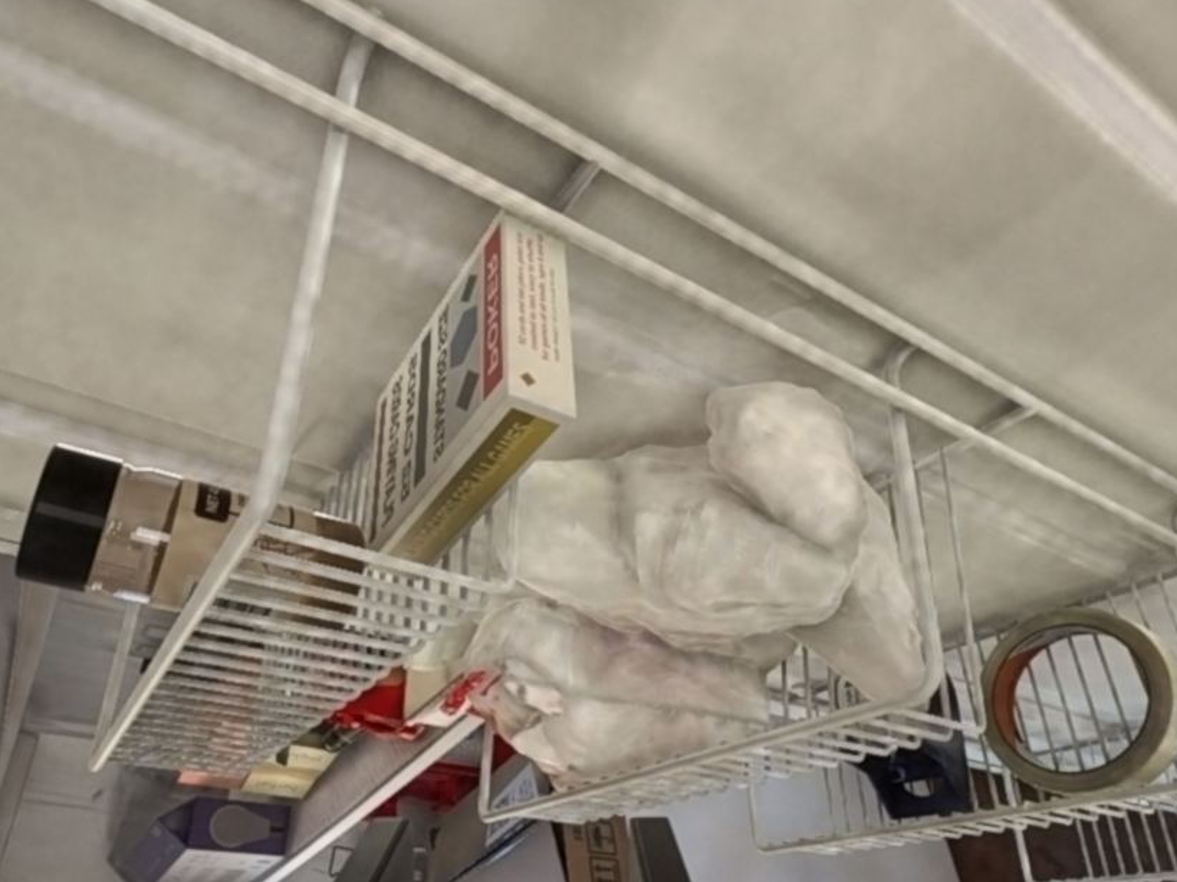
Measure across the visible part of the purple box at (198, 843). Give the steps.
Physical size ≈ 20.9 cm
Edges: (139, 840), (285, 848)
Size in pixels = √((285 - 139)² + (848 - 840)²) = 146 px
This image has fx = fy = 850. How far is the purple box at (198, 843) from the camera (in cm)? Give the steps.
Distance = focal length × physical size / size in pixels = 850 × 20.9 / 146 = 121.7 cm
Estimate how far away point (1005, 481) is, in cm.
38.7
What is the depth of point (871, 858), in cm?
149.9
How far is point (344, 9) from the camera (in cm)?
19.0
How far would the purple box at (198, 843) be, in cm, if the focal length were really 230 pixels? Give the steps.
Distance = focal length × physical size / size in pixels = 230 × 20.9 / 146 = 32.9 cm
